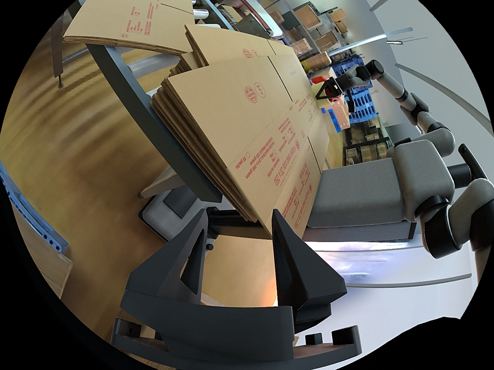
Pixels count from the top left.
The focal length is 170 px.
**if the hand moves 20 centimetres straight ahead, does it still fall short of the flat brown cardboard box @ [148, 47]
Reply YES or NO.**
YES

**Is the flat carton @ [190, 57] beyond where the jaws end up after a 40 centimetres advance along their pointing direction? Reply YES or NO.**
NO

**Would the gripper still be short of the spot at [175, 157] after advancing 40 centimetres in the direction it points? Reply YES or NO.**
NO

